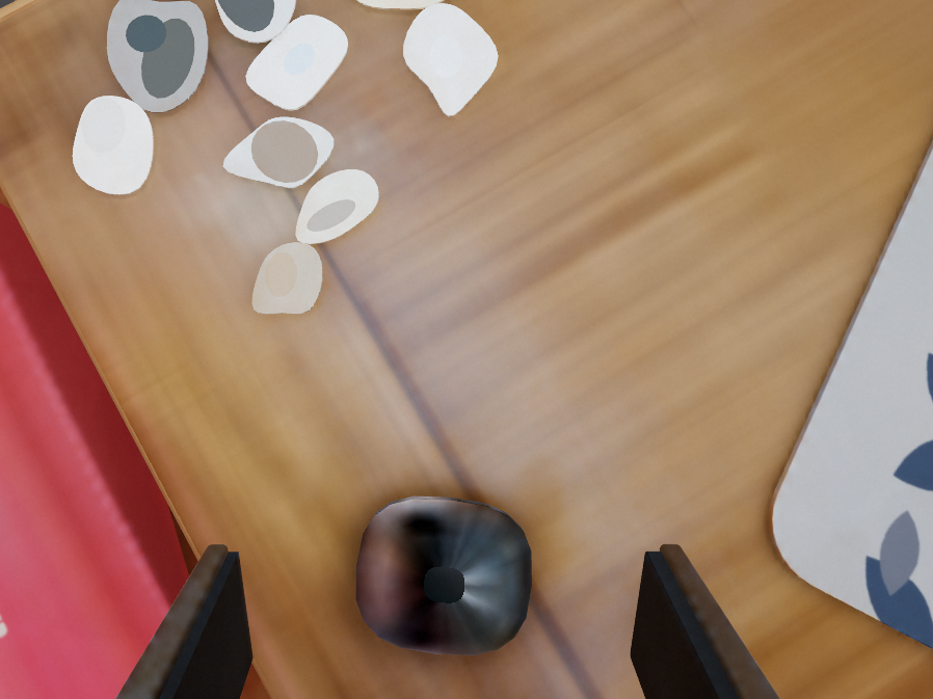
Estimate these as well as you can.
[request] Before grasping the white sticker at (427, 48), what lateral and vertical alignment move is needed (inches)? A rough figure will do.
[reply] Translate 0 inches to the left and 5 inches up.
[request] Before grasping point (924, 251), what lateral and vertical alignment move is needed (inches)? A rough figure will do.
[reply] Translate 6 inches to the right and 2 inches up.
[request] Would the hand remain short of the white sticker at (427, 48) following a 3 inches forward move along its axis?
[reply] Yep.
[request] What lateral offset separates point (928, 576) from the gripper's fingertips (inches)? A rough figure will do.
[reply] Roughly 6 inches to the right for point (928, 576).
